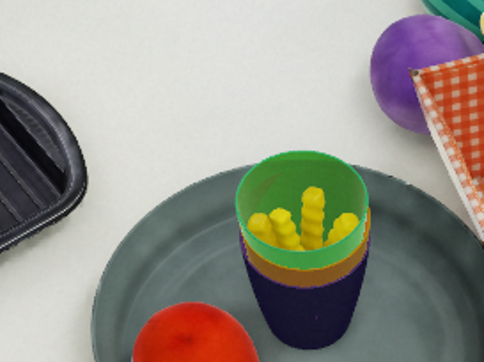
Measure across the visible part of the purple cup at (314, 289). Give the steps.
Real span ≈ 6.4 cm
Edge pixels: (251, 289), (359, 290)
Span in pixels = √((359 − 251)² + (290 − 289)²) = 108 px
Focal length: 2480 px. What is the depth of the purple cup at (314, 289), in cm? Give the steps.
Depth = focal length × real span ÷ span in pixels = 2480 × 6.4 ÷ 108 = 147.0 cm
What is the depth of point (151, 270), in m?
1.578
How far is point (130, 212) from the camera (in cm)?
162.7
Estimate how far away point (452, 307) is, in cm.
152.6
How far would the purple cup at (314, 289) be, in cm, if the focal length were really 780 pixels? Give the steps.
Depth = focal length × real span ÷ span in pixels = 780 × 6.4 ÷ 108 = 46.2 cm
